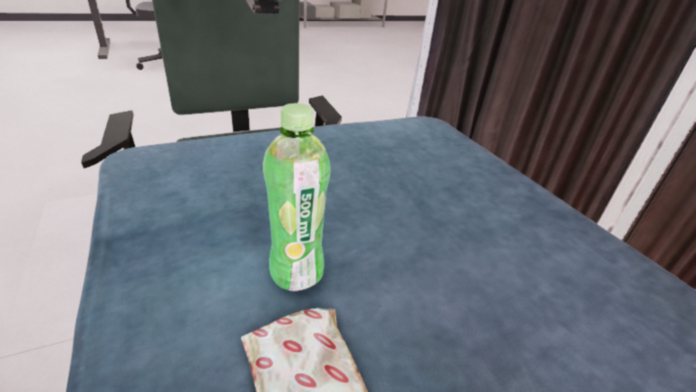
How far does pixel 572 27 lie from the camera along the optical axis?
67.9 cm

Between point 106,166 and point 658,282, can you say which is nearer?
point 658,282

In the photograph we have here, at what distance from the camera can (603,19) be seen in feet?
2.101

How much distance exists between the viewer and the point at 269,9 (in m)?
0.388

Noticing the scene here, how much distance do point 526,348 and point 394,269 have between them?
0.551 feet

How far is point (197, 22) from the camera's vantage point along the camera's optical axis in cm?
115.9

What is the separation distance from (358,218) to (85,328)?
0.352m

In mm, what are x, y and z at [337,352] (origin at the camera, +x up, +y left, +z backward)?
(-151, 10, -375)

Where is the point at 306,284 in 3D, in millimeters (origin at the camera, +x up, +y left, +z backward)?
(-101, 47, -444)

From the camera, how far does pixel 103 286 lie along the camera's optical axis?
0.437 meters

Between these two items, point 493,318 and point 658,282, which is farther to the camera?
point 658,282

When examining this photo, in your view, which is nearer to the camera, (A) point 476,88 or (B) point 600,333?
(B) point 600,333

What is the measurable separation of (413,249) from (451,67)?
0.547 m

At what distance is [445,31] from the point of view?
2.906 feet

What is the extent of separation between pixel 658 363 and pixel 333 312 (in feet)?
1.133

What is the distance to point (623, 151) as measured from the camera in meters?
0.672

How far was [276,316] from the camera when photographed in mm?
421
